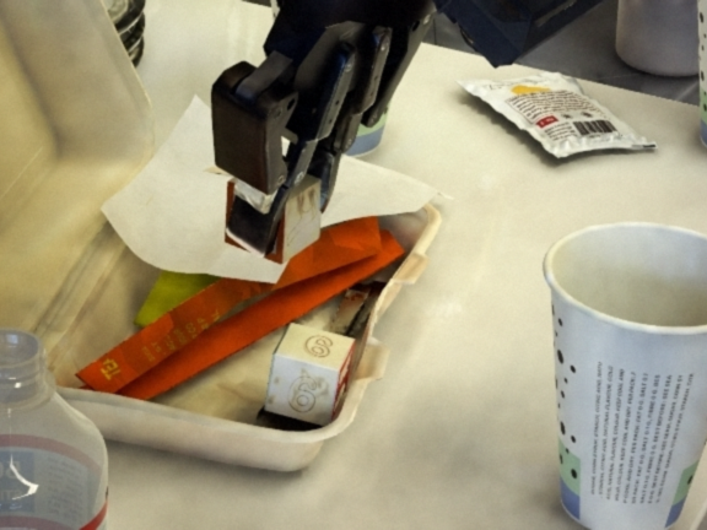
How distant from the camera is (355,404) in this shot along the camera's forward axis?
105.3cm

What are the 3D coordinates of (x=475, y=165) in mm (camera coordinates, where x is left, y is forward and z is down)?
(-66, 1325, -54)

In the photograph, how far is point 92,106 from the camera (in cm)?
123.0

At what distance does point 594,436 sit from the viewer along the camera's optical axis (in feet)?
3.29

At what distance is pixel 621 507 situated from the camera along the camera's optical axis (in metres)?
1.02

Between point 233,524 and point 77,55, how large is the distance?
304 mm

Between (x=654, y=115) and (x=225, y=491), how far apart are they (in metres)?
0.46

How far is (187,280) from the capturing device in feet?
3.82

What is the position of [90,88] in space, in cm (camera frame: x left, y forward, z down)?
(13.2, 122.7, -8.9)

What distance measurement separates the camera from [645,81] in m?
1.83

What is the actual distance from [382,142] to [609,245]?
12.87 inches

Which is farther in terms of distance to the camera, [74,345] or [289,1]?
[74,345]

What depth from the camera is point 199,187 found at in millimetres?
1222

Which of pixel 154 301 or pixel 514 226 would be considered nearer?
pixel 154 301

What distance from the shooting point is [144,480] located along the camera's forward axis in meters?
1.04

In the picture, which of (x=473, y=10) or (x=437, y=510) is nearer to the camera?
(x=473, y=10)

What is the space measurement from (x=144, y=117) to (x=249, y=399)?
198 mm
